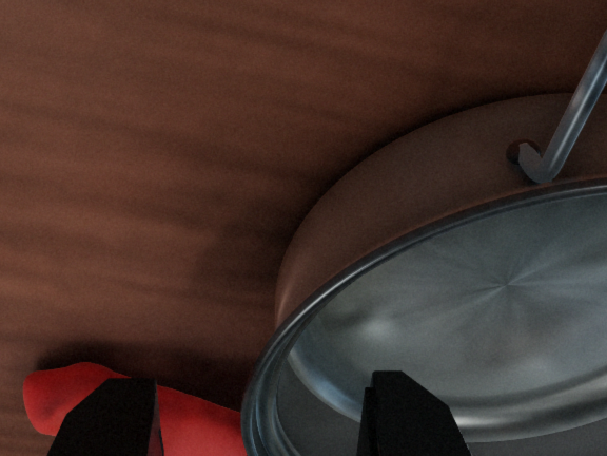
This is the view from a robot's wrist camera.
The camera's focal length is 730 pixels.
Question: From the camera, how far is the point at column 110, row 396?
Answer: 4.3 in

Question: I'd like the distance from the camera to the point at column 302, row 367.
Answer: 5.9 in

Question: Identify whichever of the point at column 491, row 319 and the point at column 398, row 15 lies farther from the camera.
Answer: the point at column 491, row 319

